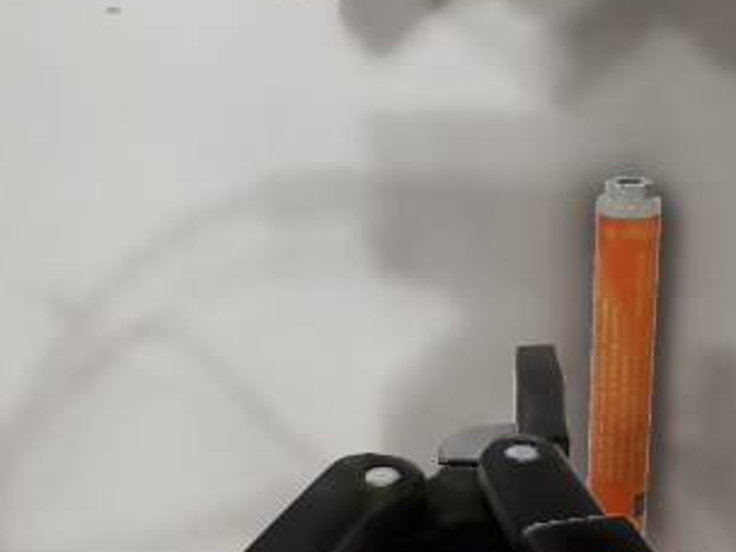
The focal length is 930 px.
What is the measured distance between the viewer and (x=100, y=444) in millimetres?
273

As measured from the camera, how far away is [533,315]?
24.6cm

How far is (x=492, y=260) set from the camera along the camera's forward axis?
9.57 inches

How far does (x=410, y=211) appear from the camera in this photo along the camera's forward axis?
0.793 ft

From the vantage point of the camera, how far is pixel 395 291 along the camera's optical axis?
24.9 cm

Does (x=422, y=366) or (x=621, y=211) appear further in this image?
(x=422, y=366)

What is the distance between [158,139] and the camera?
0.799 feet

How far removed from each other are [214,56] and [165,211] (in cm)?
4.2

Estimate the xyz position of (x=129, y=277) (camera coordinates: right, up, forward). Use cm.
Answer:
(-6.2, -0.1, 25.6)

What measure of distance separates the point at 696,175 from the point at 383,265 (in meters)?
0.084

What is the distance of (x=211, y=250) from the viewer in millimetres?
251

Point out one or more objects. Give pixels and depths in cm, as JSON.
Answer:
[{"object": "orange marker", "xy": [613, 328], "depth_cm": 22.9}]

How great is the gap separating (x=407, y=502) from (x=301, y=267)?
141mm

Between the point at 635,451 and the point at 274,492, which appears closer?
the point at 635,451

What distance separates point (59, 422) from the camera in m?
0.272

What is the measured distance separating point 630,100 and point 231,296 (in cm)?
11.6

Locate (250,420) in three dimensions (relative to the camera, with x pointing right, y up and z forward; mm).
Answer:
(-32, -41, 265)
